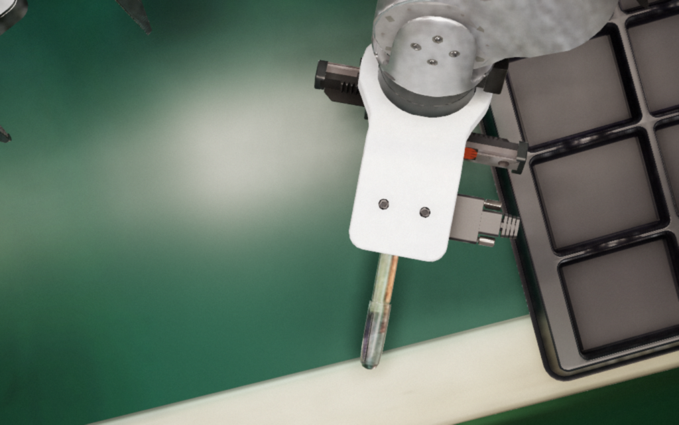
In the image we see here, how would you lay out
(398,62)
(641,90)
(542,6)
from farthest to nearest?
(641,90) > (398,62) > (542,6)

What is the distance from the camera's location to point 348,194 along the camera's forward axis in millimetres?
878

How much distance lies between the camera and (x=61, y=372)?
0.88 meters

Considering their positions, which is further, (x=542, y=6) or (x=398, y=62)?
(x=398, y=62)

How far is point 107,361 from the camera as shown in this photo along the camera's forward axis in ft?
2.89

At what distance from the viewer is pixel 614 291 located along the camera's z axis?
0.87 m

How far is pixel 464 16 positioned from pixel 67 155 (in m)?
0.32

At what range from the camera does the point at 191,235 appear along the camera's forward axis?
2.892 feet

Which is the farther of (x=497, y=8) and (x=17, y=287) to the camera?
(x=17, y=287)

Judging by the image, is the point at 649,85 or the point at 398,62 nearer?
the point at 398,62

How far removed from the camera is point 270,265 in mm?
879

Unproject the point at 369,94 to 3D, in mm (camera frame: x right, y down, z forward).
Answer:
(14, -57, 736)

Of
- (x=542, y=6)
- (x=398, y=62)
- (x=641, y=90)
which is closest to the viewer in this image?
(x=542, y=6)

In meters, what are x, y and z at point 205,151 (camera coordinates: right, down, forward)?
(-0.079, -0.035, 0.883)

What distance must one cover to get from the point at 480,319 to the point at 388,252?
0.17m

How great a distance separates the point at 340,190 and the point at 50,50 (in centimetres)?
19.0

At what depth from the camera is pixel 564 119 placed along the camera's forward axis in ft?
2.86

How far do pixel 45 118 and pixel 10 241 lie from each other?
0.07 m

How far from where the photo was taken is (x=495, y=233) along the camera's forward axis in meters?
0.73

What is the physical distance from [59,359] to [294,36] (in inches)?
9.18

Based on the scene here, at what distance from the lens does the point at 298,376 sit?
0.88 meters

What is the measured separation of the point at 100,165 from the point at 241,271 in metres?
0.10

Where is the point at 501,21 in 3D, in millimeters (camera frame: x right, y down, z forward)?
(70, -82, 650)
